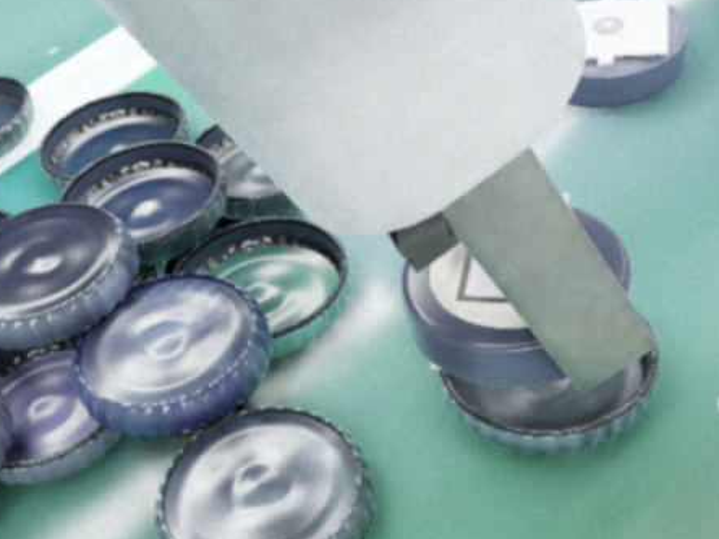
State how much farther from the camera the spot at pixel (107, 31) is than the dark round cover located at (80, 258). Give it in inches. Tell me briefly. My estimate is 7.0 in.
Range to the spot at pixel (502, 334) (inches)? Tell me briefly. It's roughly 9.7 in from the lens.
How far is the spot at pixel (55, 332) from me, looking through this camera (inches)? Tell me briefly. It's about 11.6 in away.
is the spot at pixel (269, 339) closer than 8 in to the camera no
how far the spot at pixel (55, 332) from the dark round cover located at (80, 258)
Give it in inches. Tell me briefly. Just about 1.0 in.
